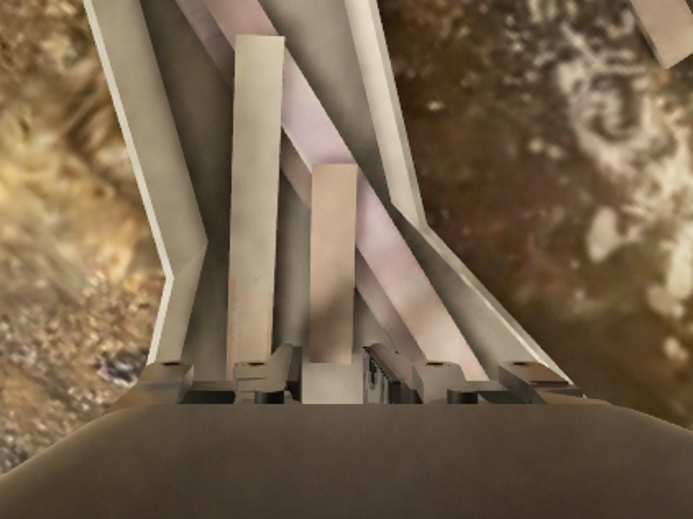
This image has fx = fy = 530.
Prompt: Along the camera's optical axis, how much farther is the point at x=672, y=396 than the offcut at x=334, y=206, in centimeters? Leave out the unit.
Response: 4.0

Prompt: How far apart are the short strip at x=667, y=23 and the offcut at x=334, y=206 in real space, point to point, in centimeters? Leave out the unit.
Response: 13.0

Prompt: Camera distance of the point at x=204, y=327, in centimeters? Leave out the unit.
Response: 19.6

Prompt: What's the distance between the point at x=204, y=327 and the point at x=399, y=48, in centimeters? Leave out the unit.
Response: 12.3

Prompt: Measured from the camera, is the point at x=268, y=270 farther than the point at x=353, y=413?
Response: Yes.

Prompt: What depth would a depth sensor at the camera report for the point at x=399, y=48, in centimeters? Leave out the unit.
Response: 18.0

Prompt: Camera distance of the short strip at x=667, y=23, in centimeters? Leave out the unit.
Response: 18.2

